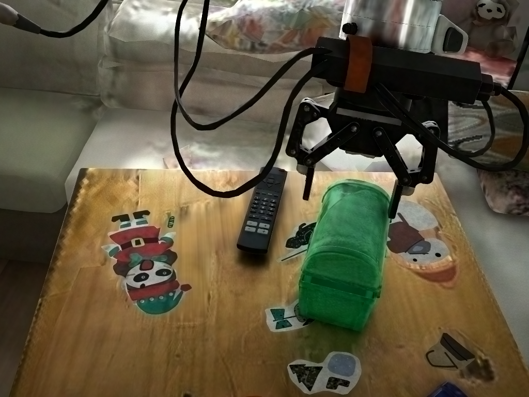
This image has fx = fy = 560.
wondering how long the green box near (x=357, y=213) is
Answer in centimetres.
15.8 centimetres

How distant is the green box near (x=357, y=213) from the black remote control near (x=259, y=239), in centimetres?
13.3 centimetres

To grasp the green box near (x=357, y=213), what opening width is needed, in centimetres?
7.8 centimetres

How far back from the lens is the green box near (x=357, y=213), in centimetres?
57.9 centimetres

